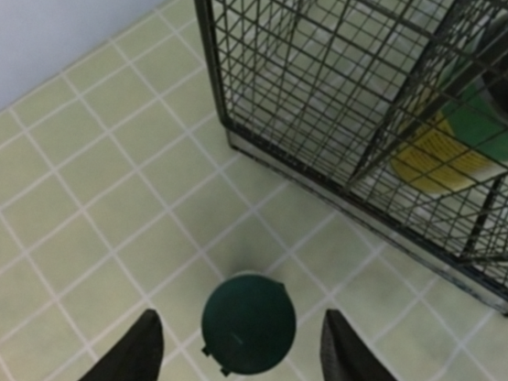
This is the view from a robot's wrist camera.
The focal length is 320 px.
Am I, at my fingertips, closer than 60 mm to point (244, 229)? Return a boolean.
False
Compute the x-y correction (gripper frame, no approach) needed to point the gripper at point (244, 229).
2 mm to the left, 14 mm down
